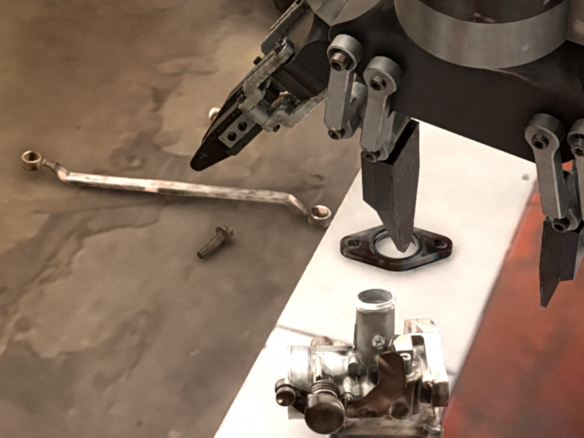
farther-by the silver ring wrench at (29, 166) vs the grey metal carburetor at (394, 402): 25.8 centimeters
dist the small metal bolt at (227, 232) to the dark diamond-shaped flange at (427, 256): 13.1 centimeters
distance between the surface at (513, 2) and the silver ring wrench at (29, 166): 64.3 centimeters
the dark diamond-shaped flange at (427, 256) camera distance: 94.6 centimeters
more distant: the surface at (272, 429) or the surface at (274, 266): the surface at (274, 266)
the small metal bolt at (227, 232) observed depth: 101.1 centimeters
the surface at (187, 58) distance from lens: 116.7 centimeters
